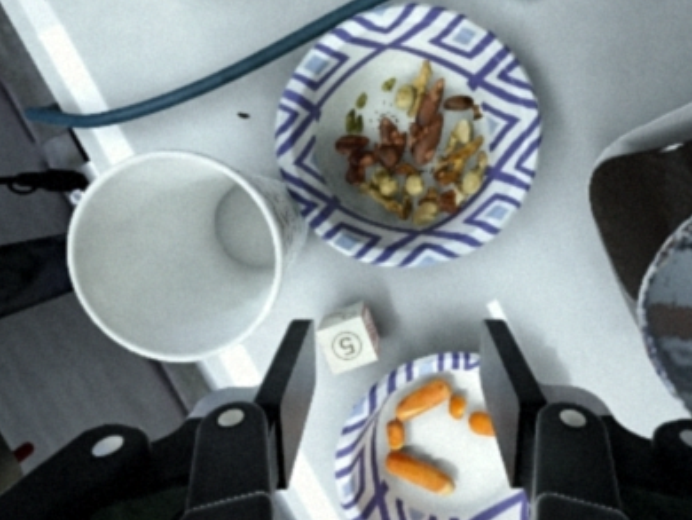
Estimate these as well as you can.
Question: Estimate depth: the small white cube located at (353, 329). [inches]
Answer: Roughly 10.9 in.

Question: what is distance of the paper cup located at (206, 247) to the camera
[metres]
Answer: 0.286 m from the camera.

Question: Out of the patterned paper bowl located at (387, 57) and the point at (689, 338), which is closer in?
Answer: The point at (689, 338), it seems.

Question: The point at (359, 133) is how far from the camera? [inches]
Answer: About 11.0 in from the camera.

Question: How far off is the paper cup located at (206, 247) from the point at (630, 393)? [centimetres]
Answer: About 29.9 cm.

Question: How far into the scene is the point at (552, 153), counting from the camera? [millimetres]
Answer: Roughly 269 mm.

